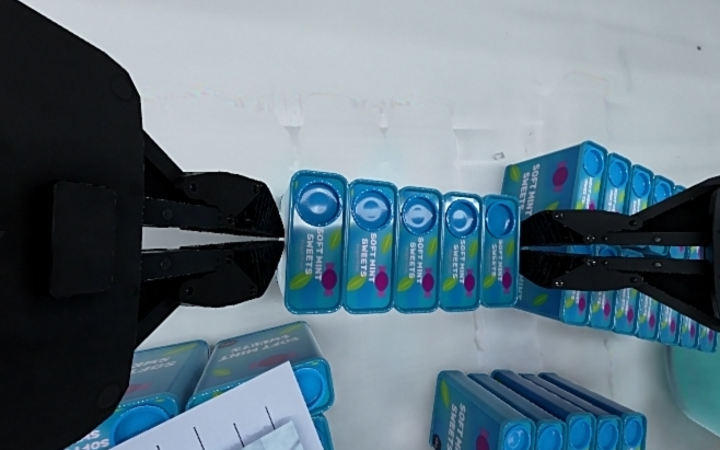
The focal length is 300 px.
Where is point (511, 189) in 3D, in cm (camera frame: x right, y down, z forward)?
(18.3, -4.1, 35.4)

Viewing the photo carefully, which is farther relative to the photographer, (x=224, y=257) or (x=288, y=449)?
(x=288, y=449)

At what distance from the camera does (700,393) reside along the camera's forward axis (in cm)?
39.6

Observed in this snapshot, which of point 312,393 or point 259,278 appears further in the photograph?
point 312,393

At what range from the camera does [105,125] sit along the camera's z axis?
0.215ft

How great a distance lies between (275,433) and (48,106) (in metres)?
0.185

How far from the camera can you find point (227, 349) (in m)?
0.244

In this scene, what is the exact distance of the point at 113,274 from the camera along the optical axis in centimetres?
6.7

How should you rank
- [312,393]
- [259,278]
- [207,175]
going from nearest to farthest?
[207,175], [259,278], [312,393]

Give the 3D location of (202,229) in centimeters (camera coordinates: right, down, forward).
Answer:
(-6.8, 0.2, 13.5)

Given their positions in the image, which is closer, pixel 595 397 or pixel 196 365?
pixel 196 365

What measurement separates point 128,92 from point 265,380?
0.169m

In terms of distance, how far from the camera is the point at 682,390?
421 millimetres

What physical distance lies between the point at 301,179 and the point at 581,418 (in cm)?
32.3

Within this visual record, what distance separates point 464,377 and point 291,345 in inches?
8.10

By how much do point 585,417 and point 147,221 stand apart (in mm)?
370

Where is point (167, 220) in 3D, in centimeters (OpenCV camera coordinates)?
(-6.1, -0.1, 9.8)

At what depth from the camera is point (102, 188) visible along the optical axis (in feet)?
0.205

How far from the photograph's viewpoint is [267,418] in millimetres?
183

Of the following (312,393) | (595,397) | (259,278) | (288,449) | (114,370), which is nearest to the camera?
(114,370)

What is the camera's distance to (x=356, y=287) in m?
0.187

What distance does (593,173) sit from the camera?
0.288m

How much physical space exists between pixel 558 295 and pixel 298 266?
24.1 cm
